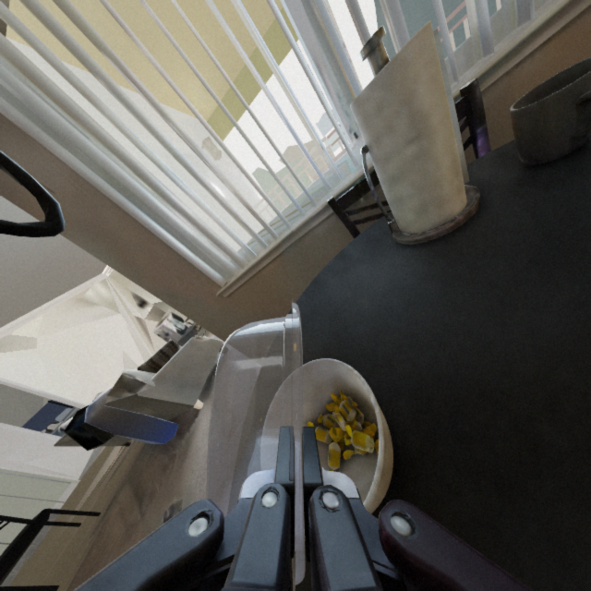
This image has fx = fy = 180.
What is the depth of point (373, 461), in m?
0.202
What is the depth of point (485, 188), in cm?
38.1
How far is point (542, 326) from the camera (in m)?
0.193
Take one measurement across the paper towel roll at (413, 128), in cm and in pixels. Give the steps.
Real span ≈ 19.1 cm
Edge pixels: (364, 140), (457, 119)
Span in pixels = √((457 − 364)² + (140 − 119)²) = 95 px
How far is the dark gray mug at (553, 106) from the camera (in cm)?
31.4
